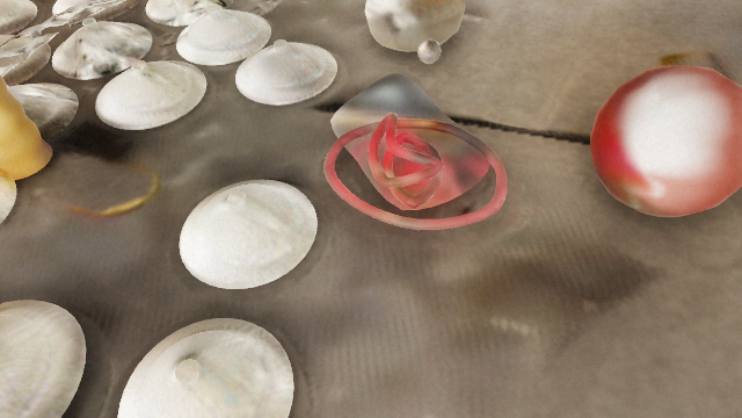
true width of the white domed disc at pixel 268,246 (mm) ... 28
